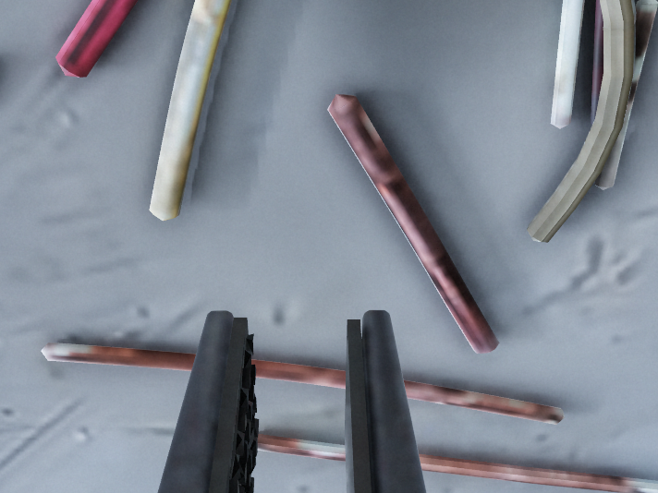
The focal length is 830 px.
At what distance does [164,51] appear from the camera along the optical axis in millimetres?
145

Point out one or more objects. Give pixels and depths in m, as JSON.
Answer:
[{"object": "white faceted stick", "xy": [566, 52], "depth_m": 0.143}, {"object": "red offcut", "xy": [73, 58], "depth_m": 0.141}, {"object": "reddish-brown strip", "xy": [468, 315], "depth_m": 0.172}]

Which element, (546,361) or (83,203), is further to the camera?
(546,361)

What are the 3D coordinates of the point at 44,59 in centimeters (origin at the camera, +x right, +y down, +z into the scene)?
(-5.0, -3.3, 14.6)

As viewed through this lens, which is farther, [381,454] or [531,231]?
[531,231]

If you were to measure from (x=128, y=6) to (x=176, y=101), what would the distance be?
18mm

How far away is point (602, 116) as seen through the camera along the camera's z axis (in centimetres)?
14.4

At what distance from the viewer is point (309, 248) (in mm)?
168

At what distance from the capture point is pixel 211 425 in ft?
0.344

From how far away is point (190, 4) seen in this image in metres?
0.141

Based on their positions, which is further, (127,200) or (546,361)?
(546,361)

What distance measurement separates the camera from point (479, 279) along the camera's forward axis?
0.566 feet

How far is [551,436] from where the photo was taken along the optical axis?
0.198 metres

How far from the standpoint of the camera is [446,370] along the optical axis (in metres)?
0.186

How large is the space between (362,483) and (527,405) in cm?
9.9

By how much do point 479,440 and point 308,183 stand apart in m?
0.081

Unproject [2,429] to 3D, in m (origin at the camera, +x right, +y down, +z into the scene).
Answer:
(-0.078, 0.044, 0.196)

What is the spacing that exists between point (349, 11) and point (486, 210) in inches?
1.90
